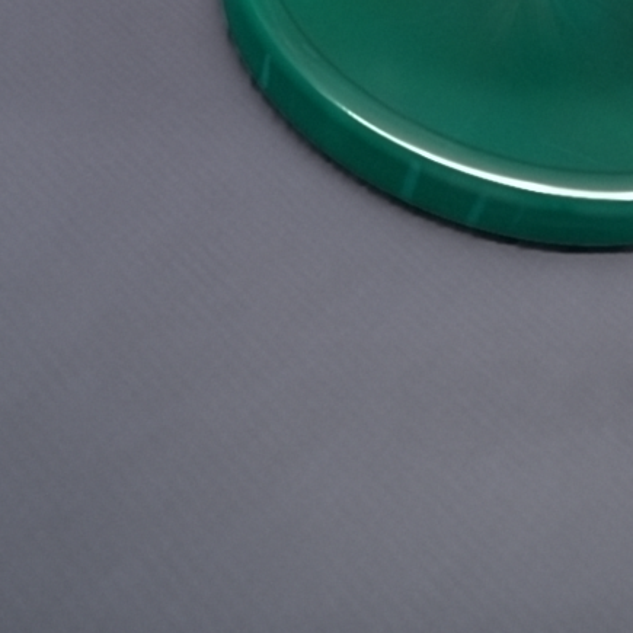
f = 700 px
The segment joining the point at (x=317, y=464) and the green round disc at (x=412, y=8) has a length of 58mm.
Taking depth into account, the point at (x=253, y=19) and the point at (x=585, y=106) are 42mm apart.
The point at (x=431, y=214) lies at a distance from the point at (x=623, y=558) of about 40mm.
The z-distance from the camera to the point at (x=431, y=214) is 81mm.
